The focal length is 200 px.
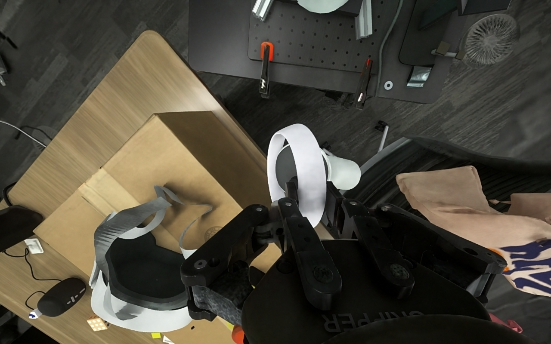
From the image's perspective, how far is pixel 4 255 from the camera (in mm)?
735

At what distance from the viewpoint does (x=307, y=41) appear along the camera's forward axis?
44.6 cm

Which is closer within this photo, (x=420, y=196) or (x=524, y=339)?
(x=524, y=339)

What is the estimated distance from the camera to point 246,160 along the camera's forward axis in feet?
1.756

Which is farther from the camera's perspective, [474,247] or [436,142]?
[436,142]

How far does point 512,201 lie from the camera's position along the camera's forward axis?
25.9cm

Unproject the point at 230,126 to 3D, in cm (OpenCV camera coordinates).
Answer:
(-12.7, -12.9, 56.5)

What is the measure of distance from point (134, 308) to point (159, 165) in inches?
8.89

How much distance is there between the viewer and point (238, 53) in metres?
0.471

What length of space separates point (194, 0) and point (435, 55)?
0.549 m

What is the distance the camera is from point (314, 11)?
40.1cm

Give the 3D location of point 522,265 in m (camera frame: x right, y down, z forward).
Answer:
(0.275, 0.104, 0.224)

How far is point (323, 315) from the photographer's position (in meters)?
0.062

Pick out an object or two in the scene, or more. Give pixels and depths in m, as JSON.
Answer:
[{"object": "white packet", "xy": [38, 248], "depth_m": 0.713}, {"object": "dark grey stand", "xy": [420, 41], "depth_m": 0.446}, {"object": "black rounded cylinder", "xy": [47, 305], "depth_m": 0.659}, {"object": "small silvery packet", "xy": [417, 79], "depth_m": 0.469}, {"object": "headset", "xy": [141, 273], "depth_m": 0.352}]

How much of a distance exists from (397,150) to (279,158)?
0.709m

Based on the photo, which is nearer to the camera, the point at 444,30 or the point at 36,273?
the point at 444,30

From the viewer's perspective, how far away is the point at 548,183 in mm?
312

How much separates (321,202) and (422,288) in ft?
0.277
